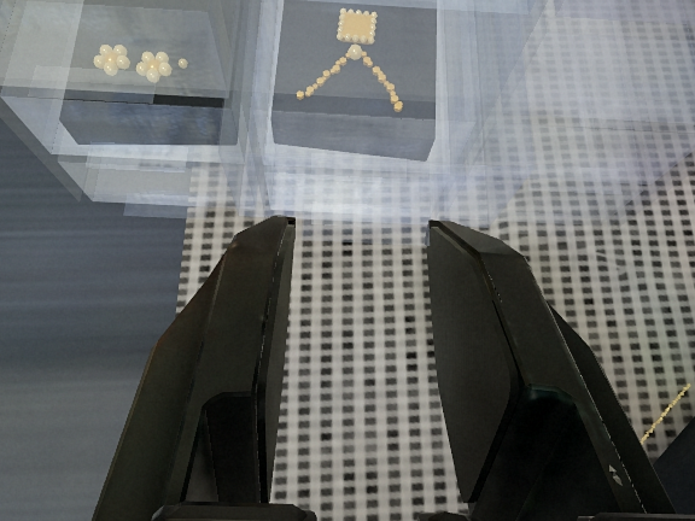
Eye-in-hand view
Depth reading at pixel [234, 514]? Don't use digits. Three centimetres
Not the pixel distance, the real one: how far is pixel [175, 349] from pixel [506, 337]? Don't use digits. Four centimetres
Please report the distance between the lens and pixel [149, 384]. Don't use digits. Seven centimetres
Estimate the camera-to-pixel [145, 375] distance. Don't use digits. Seven centimetres
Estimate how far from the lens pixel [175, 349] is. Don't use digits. Seven centimetres
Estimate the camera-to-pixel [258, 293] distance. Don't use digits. Seven centimetres
